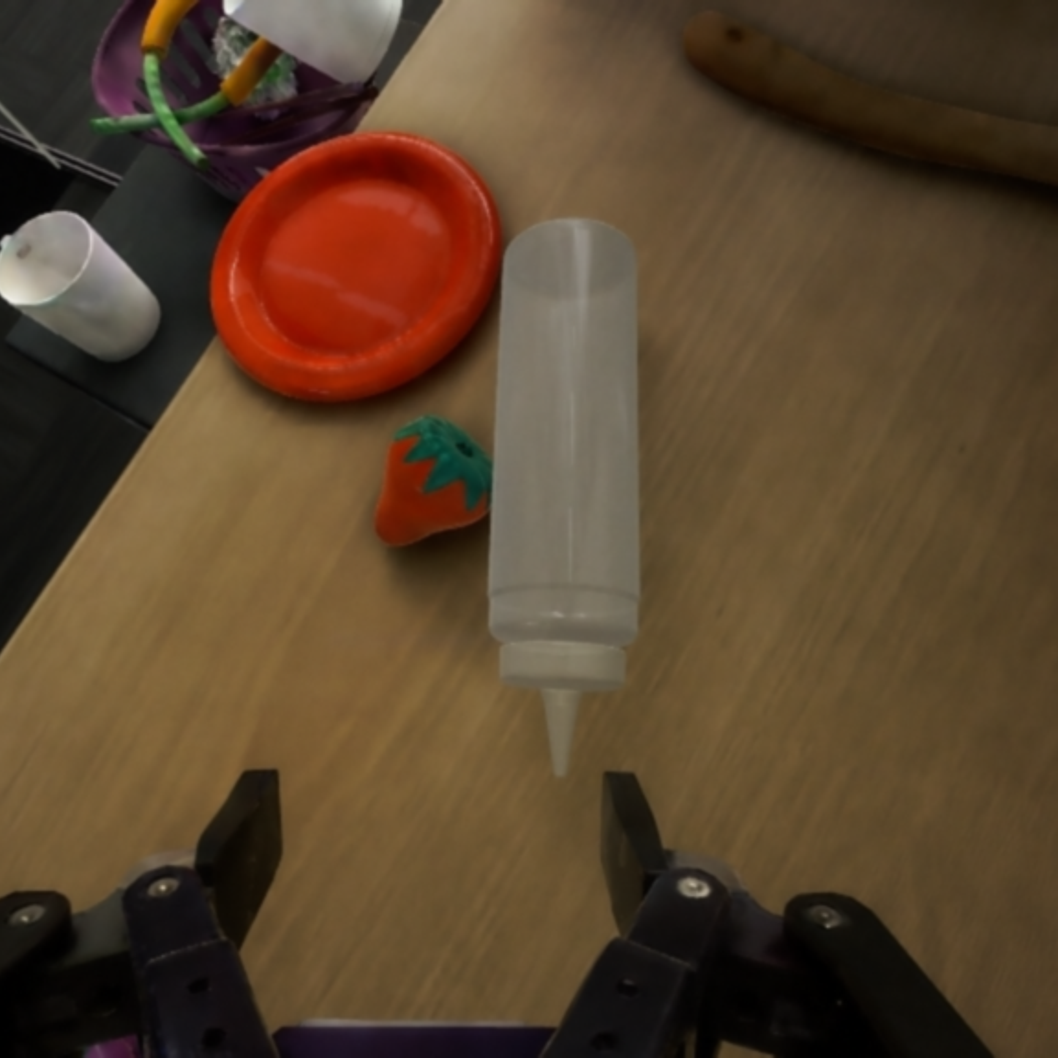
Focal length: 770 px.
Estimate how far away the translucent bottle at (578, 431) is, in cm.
26.4
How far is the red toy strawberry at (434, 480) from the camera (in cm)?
28.1
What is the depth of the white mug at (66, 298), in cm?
53.1
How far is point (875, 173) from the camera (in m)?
0.307
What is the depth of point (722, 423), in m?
0.291
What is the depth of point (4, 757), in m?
0.316
